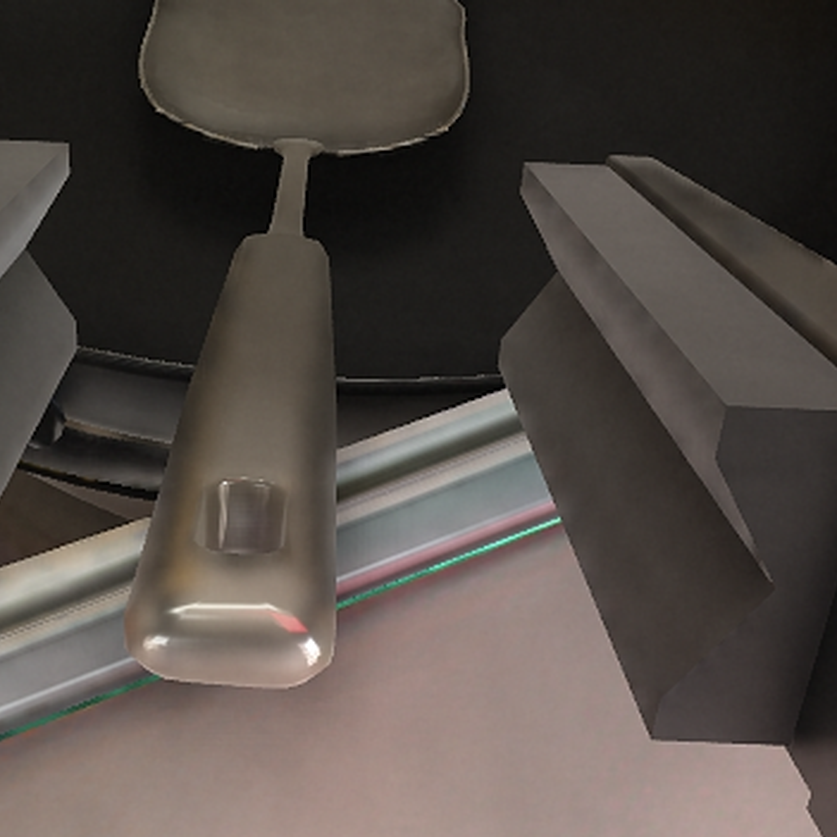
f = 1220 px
Relative to the jaws and in their own frame, the spot at (361,363) is 1.6 cm to the right, 7.2 cm down and 17.7 cm forward.
The side-to-side move that centers the gripper on the spot at (225,413) is 0.8 cm to the left.
Centering the tool tip on the spot at (377,430) calls for a sideways translation of 1.4 cm to the right.
The remaining forward travel before the fingers are even with the spot at (377,430) is 8.2 cm.
